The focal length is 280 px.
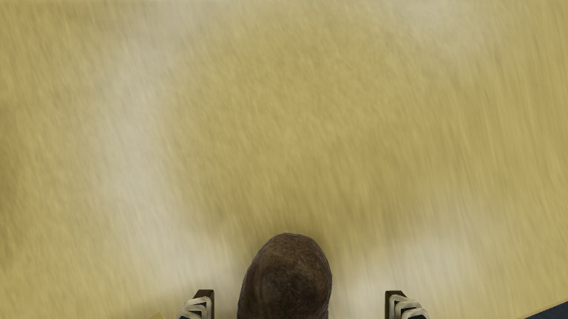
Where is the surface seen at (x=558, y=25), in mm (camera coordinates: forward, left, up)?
(147, -145, 71)

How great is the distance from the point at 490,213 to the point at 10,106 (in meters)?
0.272

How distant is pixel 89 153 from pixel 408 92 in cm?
17.9

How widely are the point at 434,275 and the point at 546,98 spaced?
111 mm

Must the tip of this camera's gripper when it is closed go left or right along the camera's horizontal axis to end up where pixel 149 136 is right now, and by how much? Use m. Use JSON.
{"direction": "left", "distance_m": 0.081}

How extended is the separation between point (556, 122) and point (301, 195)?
0.140 metres

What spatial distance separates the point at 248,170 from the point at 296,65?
0.064 metres

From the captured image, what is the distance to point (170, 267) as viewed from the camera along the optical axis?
15.4 centimetres

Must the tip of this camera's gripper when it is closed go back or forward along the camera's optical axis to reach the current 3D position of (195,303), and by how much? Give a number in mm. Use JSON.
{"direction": "back", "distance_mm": 24}

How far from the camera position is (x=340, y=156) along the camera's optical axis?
0.495 ft

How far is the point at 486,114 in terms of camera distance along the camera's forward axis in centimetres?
14.8

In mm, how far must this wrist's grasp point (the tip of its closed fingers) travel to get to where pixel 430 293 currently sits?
74

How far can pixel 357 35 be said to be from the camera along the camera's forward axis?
0.494ft

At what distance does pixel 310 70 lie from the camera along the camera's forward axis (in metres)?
0.151

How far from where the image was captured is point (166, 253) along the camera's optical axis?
0.506ft

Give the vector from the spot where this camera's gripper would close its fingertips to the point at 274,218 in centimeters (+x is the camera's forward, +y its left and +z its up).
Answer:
(1.8, 1.1, 3.6)

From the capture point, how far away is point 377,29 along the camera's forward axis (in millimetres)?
150

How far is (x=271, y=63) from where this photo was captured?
15.2 cm

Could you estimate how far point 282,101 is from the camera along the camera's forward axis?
0.152 m

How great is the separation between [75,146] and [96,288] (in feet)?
0.264

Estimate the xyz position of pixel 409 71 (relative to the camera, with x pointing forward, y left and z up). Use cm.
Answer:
(14.9, -6.7, 4.8)

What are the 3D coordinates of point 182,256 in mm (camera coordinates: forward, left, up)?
(154, 56, -54)
